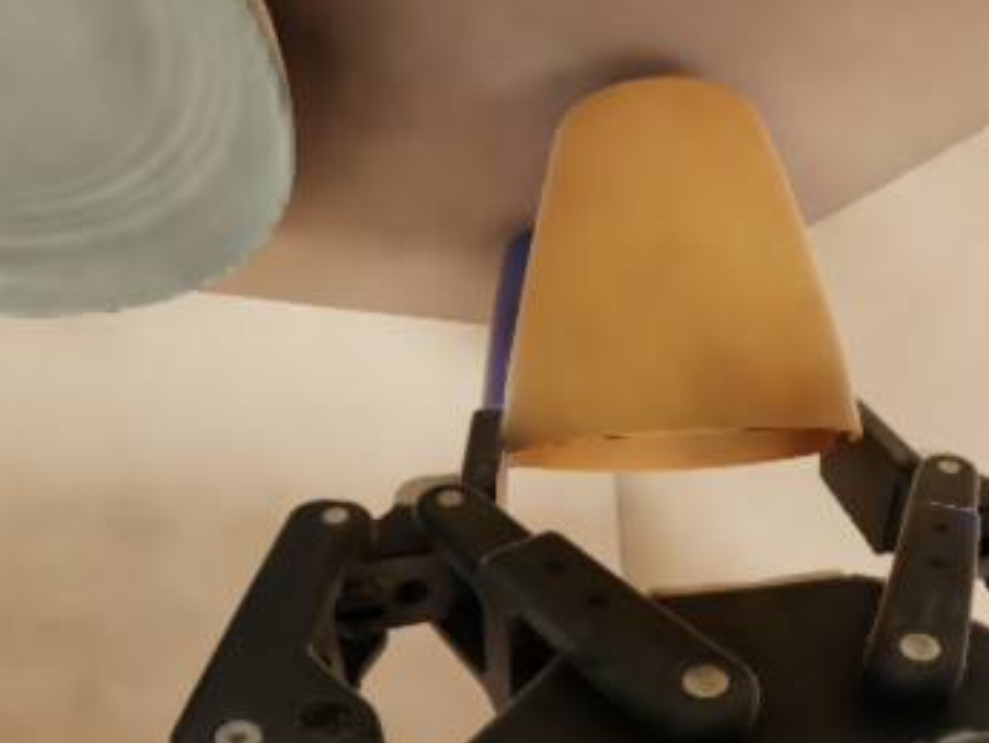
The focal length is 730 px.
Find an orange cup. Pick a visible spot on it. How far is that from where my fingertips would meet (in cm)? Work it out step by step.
Where the fingertips would meet: at (663, 425), depth ~ 16.9 cm
Orange cup: at (680, 268), depth ~ 12.7 cm
Ahead = object depth - fingertip depth = 12.7 - 16.9 = -4.2 cm
Right of the fingertips ~ -0.4 cm
Down from the fingertips ~ -3.7 cm
Straight-line distance = sqrt(ahead**2 + right**2 + down**2) = sqrt((-4.2)**2 + (-0.4)**2 + (-3.7)**2) = 5.6 cm
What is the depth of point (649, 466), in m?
0.184
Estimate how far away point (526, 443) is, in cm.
13.0
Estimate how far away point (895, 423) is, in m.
0.227
